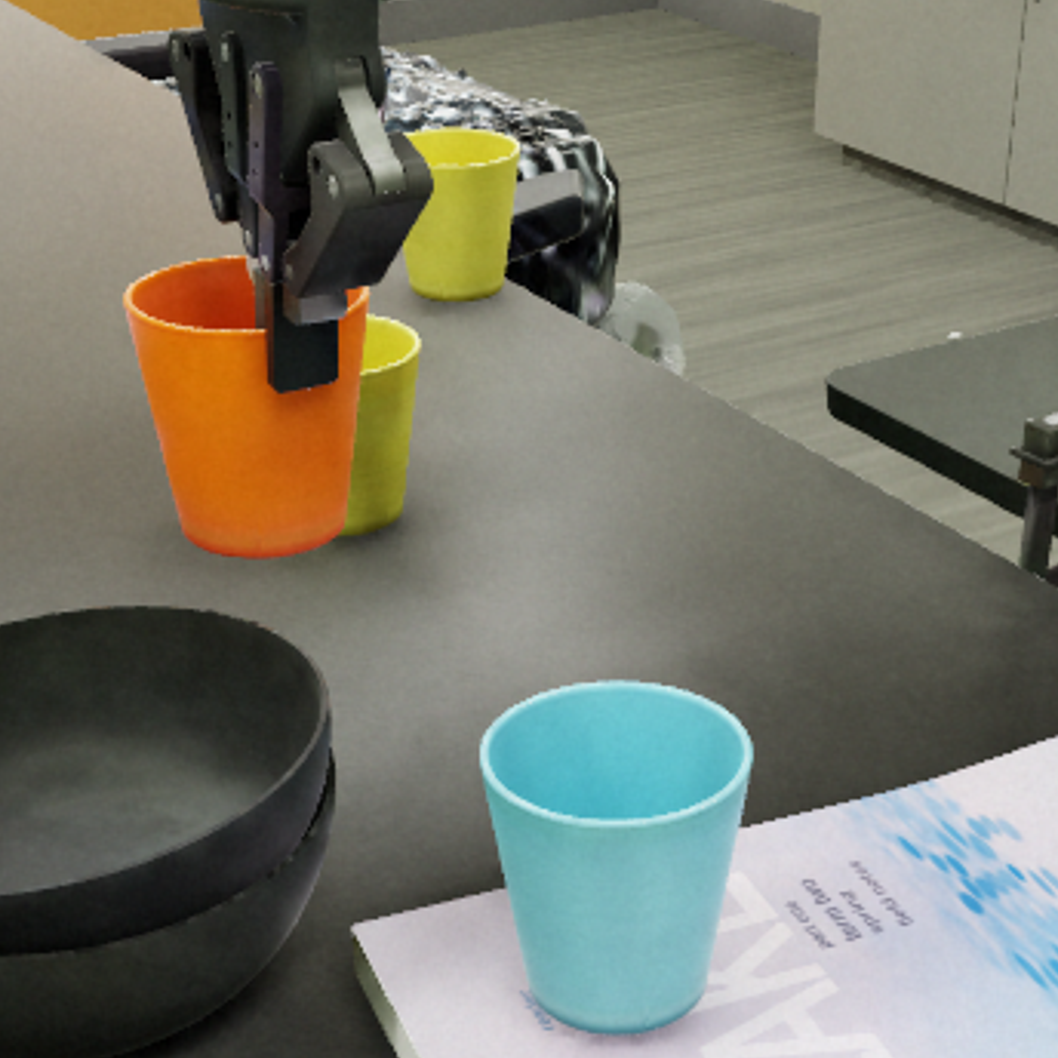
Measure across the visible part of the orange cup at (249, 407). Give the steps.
Actual size ~ 6.7 cm
Edge pixels: (147, 397), (356, 419)
Apparent size = sqrt((356 - 147)**2 + (419 - 397)**2) = 210 px
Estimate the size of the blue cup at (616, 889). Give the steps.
Actual size ~ 10.5 cm
Edge pixels: (616, 683), (616, 1035)
Apparent size = 1035 - 683 = 352 px
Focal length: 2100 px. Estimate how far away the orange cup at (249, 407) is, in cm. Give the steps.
Distance = focal length * actual size / apparent size = 2100 * 6.7 / 210 = 67.0 cm
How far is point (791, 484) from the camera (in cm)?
101.1
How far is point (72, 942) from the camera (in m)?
0.588
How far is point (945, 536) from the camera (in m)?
0.964
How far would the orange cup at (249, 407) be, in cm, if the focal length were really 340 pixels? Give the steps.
Distance = focal length * actual size / apparent size = 340 * 6.7 / 210 = 10.8 cm
